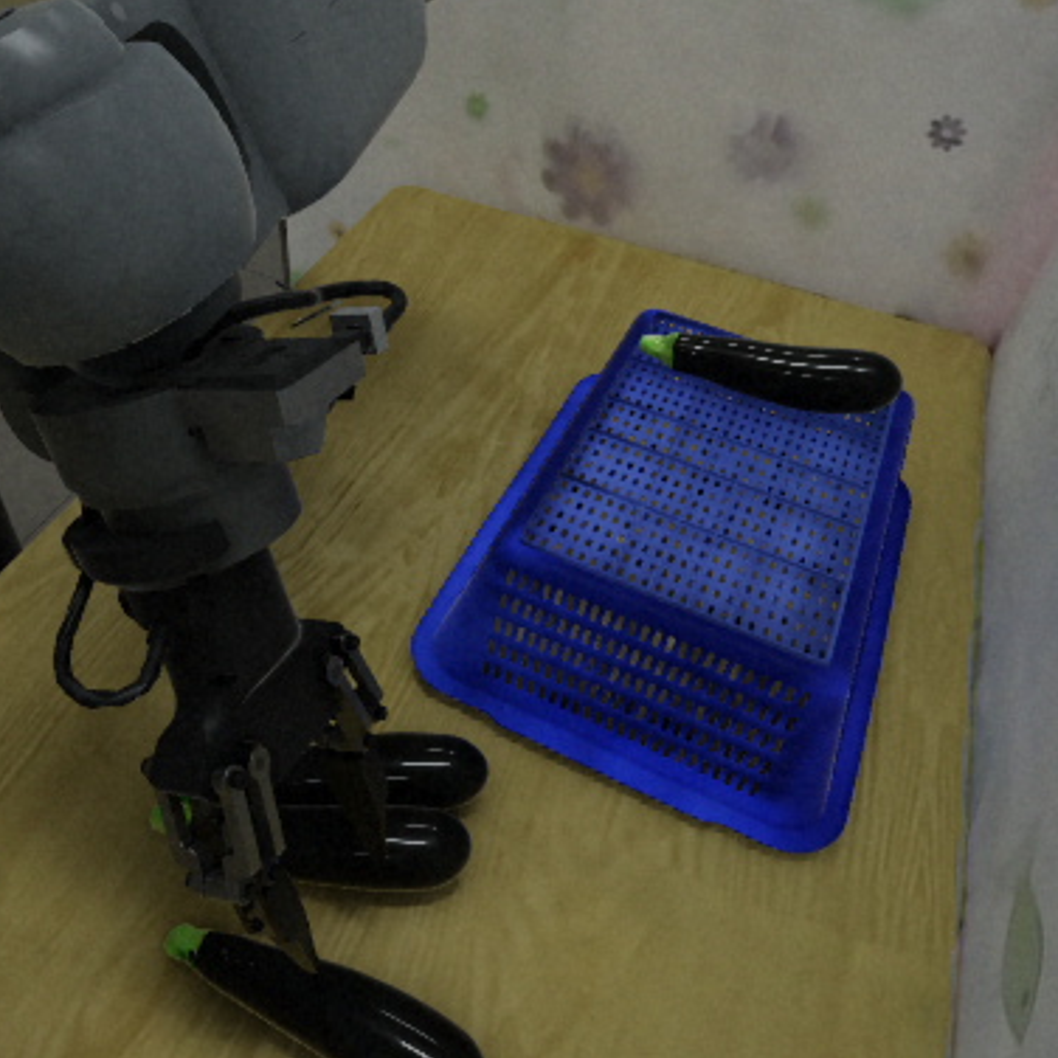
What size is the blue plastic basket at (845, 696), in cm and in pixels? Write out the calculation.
Actual size ≈ 27.5 cm
Edge pixels: (503, 490), (886, 637)
Size in pixels = sqrt((886 - 503)^2 + (637 - 490)^2) = 410 px
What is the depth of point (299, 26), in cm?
31.3
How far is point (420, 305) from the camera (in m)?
0.840
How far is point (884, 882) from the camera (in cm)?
50.4
